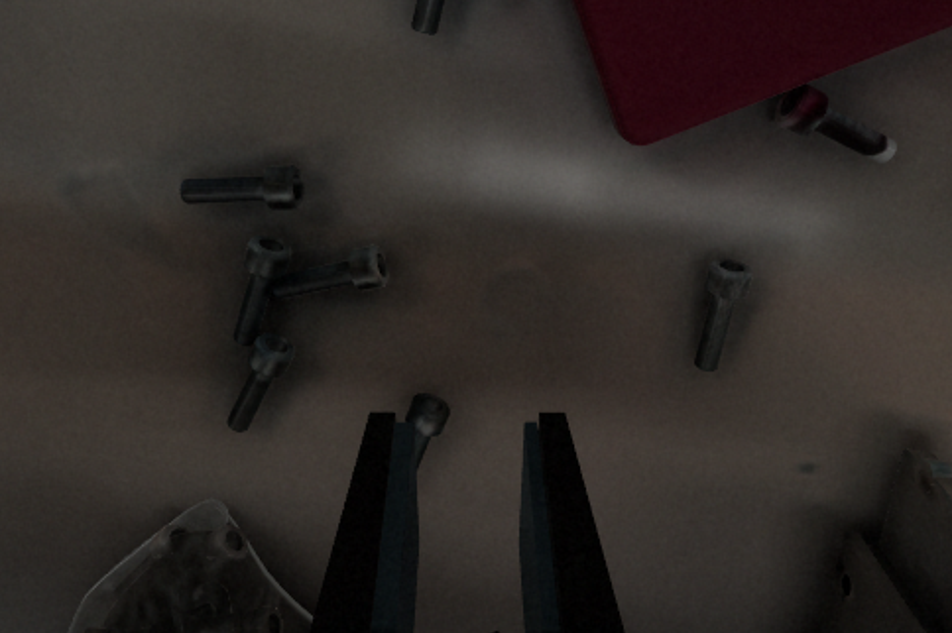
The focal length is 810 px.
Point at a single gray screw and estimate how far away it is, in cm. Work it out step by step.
Location: (728, 274)
Edge pixels: (705, 371), (733, 259)
Size in pixels = sqrt((733 - 705)**2 + (371 - 259)**2) = 115 px
Physical size ~ 2.7 cm
Depth = focal length * physical size / size in pixels = 810 * 2.7 / 115 = 19.0 cm
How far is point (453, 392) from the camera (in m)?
0.198
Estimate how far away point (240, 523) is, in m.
0.211
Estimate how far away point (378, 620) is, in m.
0.098
